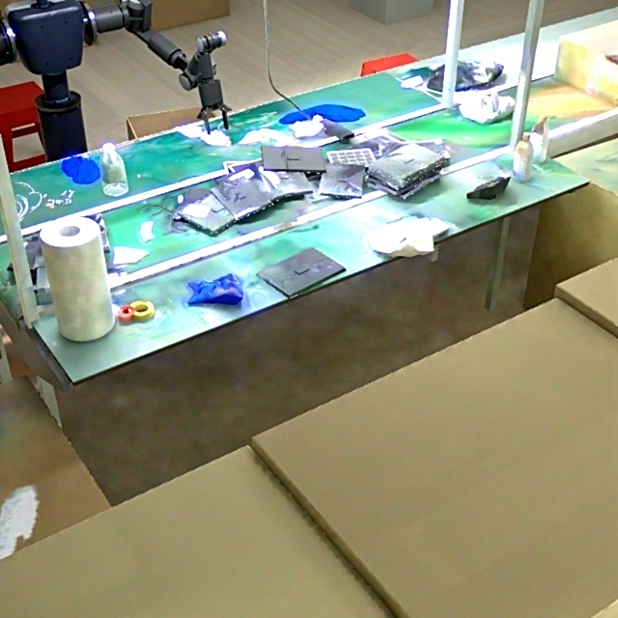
Question: For this image, determine the depth of the labelled panel seen at (208, 211). Give it in m.
Answer: Close to 3.22 m.

Question: Report the depth value at the bottle seen at (519, 172). Give it in m.
Answer: Around 3.42 m.

Question: More than 7 m between the camera and the spot at (615, 87)? Reply YES or NO.
Answer: NO

Question: Nearer to camera: the spot at (498, 56), or the spot at (468, 364)?
Answer: The spot at (468, 364) is in front.

Question: I want to know how far the spot at (582, 164) is from the camera. Give it in m.
Answer: Its depth is about 3.68 m.

Question: Depth difference? the spot at (16, 11) vs. the spot at (221, 259). Give it in m.
Answer: Approximately 0.56 m.

Question: Camera-to-spot at (569, 95) range, in m?
Answer: About 4.05 m from the camera.

